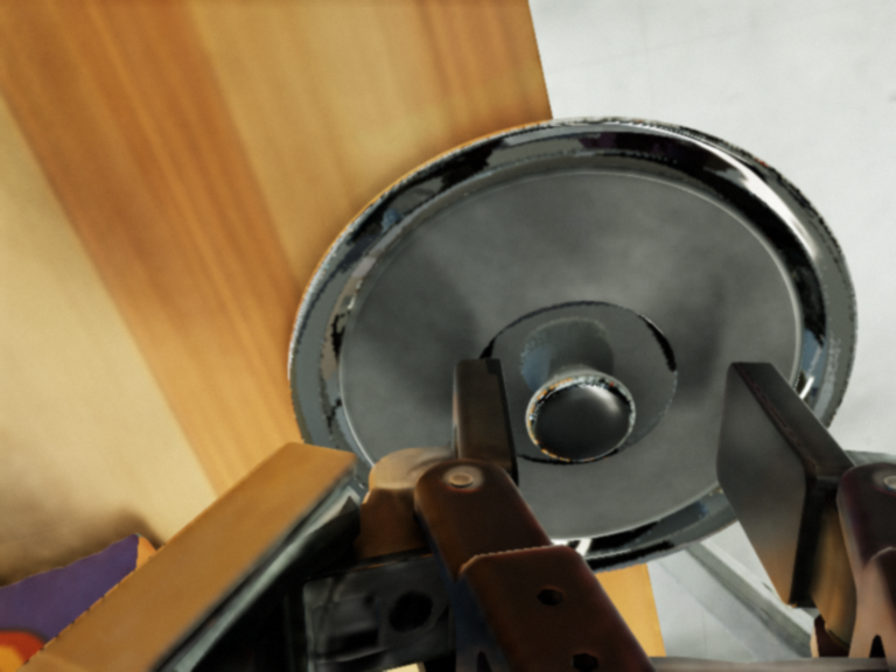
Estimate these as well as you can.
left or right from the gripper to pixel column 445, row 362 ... left
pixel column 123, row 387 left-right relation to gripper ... left
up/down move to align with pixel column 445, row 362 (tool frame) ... 0.4 centimeters up
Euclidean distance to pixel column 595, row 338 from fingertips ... 1.2 centimeters
